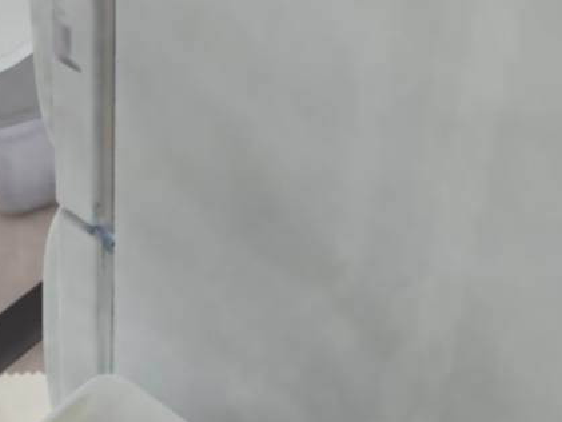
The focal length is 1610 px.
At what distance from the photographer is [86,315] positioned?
1.475m

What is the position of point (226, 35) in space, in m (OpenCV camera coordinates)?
(-0.038, -0.123, 1.130)

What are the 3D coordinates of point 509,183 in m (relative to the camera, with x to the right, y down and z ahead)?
(0.146, -0.017, 1.028)

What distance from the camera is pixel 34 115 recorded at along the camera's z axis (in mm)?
2649

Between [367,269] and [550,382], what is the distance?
15.7 centimetres

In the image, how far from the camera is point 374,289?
117.9cm

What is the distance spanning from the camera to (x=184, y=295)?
1.350 m

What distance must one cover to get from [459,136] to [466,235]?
81 millimetres

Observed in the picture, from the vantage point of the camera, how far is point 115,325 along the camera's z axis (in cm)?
145.0

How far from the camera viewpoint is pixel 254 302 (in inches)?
50.76

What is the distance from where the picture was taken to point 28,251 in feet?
9.047

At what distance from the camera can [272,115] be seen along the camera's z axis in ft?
3.757

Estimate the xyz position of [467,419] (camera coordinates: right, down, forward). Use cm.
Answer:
(13.8, 15.4, 119.3)

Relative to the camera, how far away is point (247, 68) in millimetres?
1135
